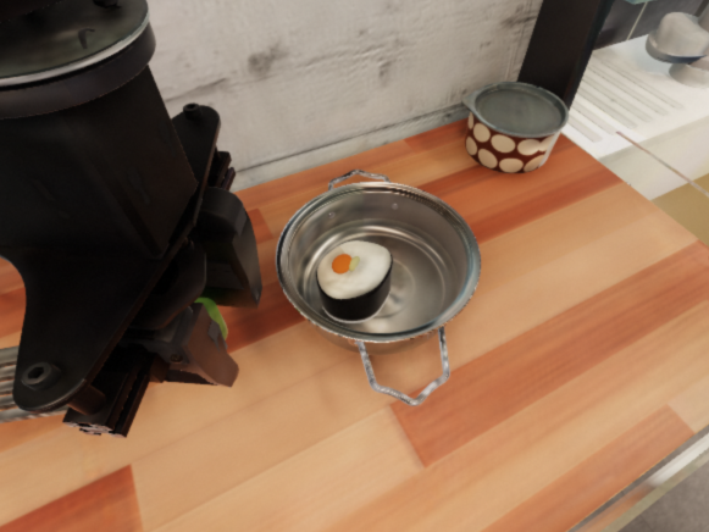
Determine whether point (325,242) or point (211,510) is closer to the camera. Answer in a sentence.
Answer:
Of point (325,242) and point (211,510), the camera is closer to point (211,510).
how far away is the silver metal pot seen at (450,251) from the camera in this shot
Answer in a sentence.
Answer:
Relative to the camera, the silver metal pot seen at (450,251) sits at a depth of 216 millimeters.
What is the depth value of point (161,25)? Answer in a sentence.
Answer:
Point (161,25) is at a depth of 185 millimeters.
